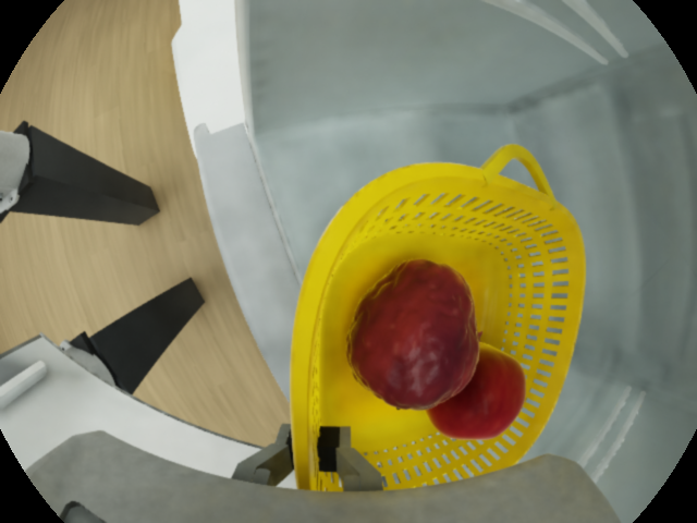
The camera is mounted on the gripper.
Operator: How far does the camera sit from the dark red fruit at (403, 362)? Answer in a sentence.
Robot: The distance from the camera to the dark red fruit at (403, 362) is 10.4 cm.
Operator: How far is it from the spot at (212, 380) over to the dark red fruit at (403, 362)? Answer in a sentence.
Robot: The distance of the spot at (212, 380) from the dark red fruit at (403, 362) is about 144.3 cm.
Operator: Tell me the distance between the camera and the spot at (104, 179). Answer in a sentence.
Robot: The spot at (104, 179) is at a depth of 56.5 cm.
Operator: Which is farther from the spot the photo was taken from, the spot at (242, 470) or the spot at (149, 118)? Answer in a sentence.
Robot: Of the spot at (242, 470) and the spot at (149, 118), the more distant from the viewpoint is the spot at (149, 118).
